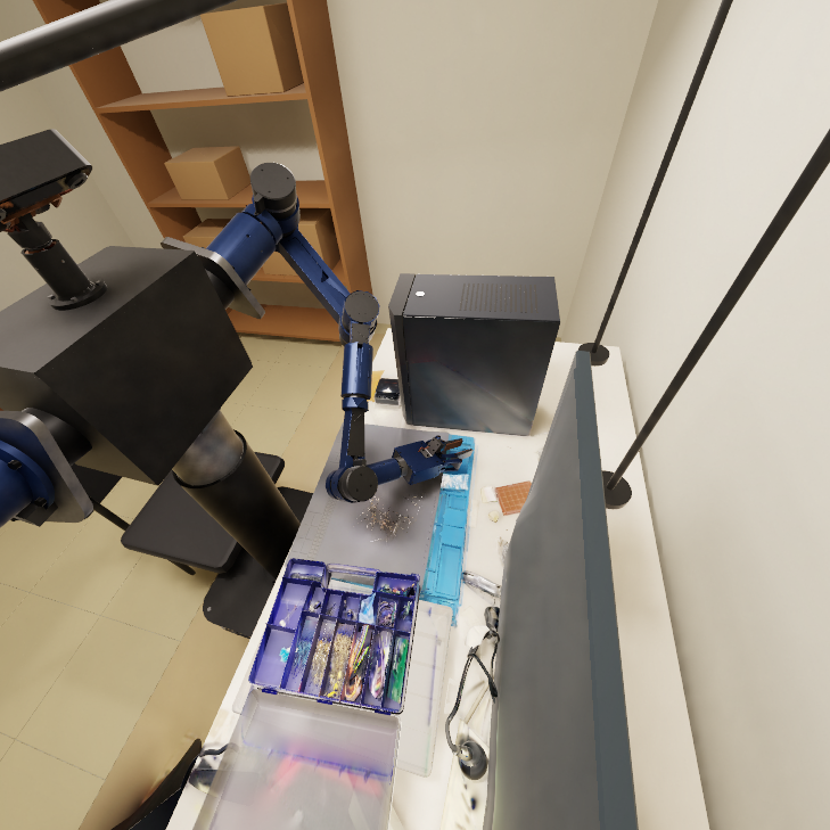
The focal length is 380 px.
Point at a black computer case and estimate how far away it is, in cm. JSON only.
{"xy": [486, 346], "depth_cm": 79.5}
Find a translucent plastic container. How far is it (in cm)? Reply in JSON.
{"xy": [285, 748], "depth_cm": 57.1}
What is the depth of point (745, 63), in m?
0.738
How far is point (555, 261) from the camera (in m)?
2.112
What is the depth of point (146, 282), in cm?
53.4
